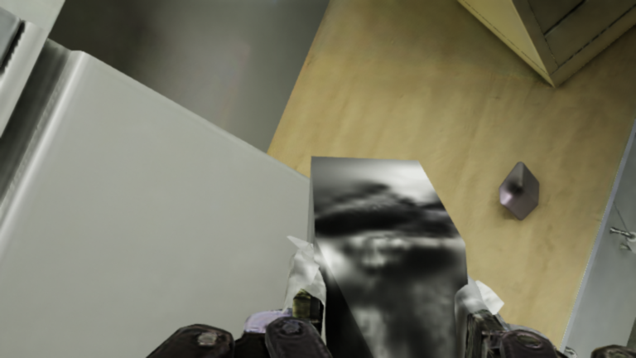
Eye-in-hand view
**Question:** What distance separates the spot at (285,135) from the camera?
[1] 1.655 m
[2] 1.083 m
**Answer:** 2

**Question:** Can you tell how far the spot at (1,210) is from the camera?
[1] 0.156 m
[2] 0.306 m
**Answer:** 2

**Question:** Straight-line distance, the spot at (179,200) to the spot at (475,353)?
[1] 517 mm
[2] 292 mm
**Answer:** 2

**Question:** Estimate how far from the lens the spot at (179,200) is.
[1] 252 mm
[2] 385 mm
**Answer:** 2

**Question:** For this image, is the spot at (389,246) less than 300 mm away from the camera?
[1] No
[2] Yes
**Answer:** 2

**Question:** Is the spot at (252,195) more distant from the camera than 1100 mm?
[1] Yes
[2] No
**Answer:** 2

